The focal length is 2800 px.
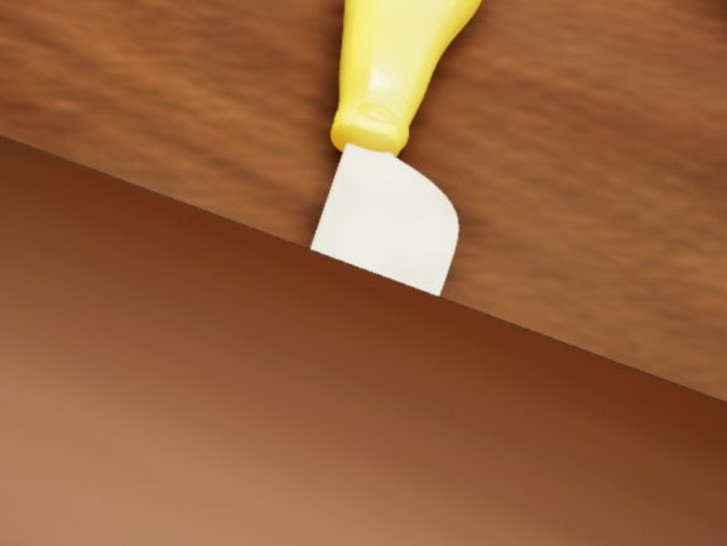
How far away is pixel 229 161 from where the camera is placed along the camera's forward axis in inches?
20.95

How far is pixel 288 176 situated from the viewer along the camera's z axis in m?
0.531

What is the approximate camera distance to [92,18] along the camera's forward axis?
549mm

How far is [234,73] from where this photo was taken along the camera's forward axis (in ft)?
1.781

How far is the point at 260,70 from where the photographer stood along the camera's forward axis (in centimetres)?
54.4

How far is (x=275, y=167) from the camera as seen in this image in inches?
20.93

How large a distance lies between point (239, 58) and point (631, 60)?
77 millimetres

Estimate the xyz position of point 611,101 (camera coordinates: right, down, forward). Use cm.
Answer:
(4.8, -3.3, 54.2)

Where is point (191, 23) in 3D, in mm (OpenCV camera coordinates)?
(-34, -49, 549)

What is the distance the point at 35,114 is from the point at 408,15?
74 millimetres

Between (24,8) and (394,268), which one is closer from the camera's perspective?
(394,268)

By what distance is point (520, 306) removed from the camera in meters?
0.516

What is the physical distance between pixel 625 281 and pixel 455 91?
0.173 feet

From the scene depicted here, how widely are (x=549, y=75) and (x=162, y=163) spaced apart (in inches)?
3.06

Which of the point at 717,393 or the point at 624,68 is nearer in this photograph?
the point at 717,393

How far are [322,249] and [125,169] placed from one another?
44mm

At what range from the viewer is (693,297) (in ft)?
1.701

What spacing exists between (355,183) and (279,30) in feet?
0.145

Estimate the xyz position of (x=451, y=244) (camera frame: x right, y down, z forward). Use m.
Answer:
(0.016, -0.005, 0.518)

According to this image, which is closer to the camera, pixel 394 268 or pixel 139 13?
pixel 394 268

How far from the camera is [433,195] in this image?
1.714 feet
